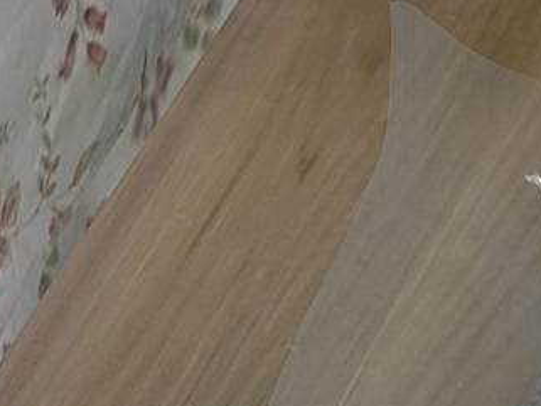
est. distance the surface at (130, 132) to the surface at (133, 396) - 0.2 m.
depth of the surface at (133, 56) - 1.7 m.
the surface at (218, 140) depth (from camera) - 1.7 m.
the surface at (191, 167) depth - 1.7 m.
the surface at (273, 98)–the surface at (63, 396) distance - 0.2 m.
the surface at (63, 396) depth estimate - 1.6 m.
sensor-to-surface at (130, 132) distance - 1.7 m.
